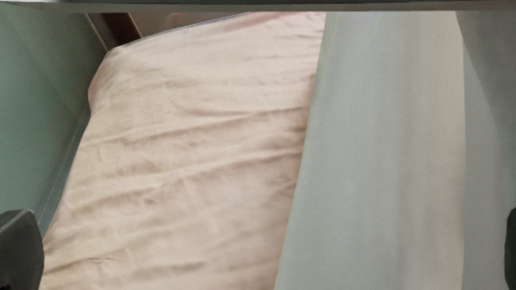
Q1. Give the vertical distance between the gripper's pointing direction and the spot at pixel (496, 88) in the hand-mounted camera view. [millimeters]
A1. Up by 24 millimetres

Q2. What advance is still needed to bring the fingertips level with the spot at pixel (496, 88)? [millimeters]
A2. 13 millimetres

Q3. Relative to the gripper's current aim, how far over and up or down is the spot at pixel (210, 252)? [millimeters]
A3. Left by 55 millimetres, then down by 277 millimetres

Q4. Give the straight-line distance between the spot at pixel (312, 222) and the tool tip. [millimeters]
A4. 114 millimetres

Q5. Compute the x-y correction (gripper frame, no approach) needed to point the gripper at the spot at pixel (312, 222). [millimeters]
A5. Right by 15 millimetres, then down by 74 millimetres

